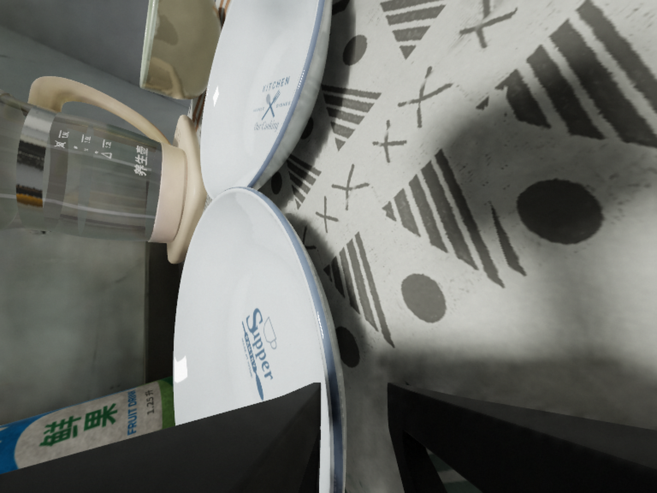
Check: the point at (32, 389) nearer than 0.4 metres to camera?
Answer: yes
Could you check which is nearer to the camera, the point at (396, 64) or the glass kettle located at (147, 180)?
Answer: the point at (396, 64)
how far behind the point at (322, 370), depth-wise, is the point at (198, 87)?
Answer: 0.180 metres
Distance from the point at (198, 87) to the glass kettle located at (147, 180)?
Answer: 0.137 metres
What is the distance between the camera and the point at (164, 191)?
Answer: 0.269 metres
